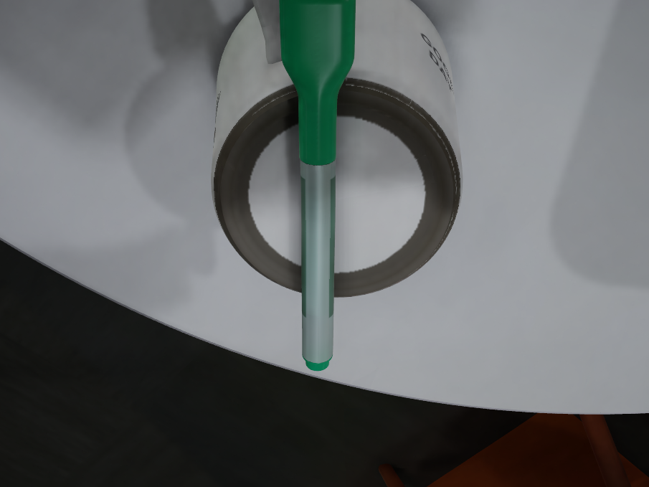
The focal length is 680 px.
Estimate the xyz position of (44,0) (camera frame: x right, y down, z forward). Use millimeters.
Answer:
(-106, -92, 259)

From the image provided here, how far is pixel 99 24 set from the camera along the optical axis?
26.4cm

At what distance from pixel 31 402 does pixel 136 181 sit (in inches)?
49.24

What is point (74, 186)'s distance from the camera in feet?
0.986

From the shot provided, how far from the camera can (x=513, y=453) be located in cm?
146.2

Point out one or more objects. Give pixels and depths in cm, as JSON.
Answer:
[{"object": "green marker", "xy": [313, 229], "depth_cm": 19.5}]

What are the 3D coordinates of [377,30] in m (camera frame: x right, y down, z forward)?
(0.017, -0.066, 0.213)

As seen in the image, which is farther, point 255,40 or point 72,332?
point 72,332

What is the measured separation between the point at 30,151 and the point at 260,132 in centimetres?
14.9

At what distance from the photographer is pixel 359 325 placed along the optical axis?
0.340 meters

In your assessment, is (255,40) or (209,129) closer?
(255,40)

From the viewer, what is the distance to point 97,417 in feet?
4.611

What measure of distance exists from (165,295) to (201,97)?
0.339 ft

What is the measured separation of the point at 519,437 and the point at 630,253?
1220mm

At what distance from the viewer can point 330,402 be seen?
1383mm

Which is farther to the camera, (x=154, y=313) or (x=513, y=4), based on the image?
(x=154, y=313)

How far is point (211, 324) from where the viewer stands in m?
0.340

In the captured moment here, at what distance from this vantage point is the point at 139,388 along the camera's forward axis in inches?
53.67
